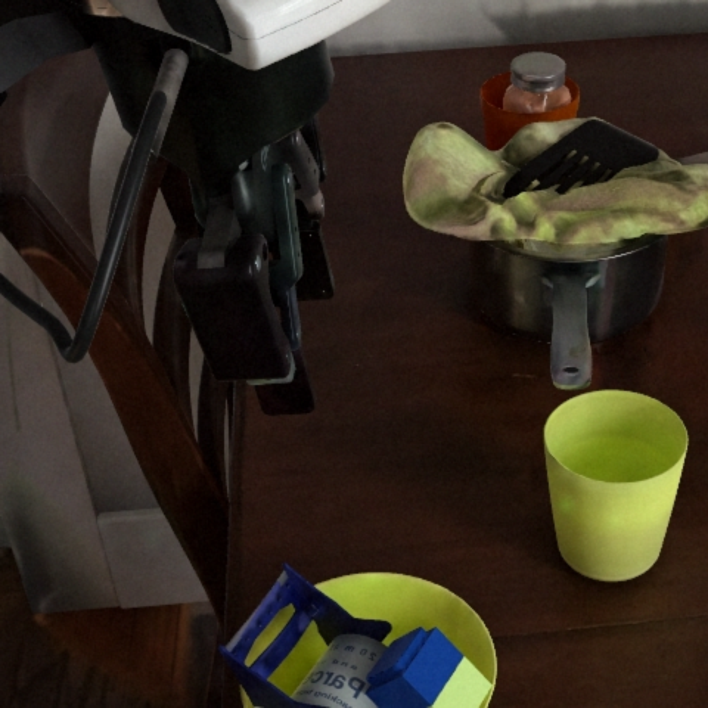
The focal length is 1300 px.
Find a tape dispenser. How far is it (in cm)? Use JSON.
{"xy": [334, 685], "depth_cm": 59.4}
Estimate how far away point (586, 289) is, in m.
0.850
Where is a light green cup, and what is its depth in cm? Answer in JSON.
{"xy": [595, 432], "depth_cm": 72.5}
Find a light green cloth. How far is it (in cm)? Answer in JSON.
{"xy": [645, 204], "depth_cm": 82.9}
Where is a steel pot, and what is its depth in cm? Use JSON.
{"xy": [530, 294], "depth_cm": 85.9}
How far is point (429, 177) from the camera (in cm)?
85.6
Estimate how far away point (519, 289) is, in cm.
86.1
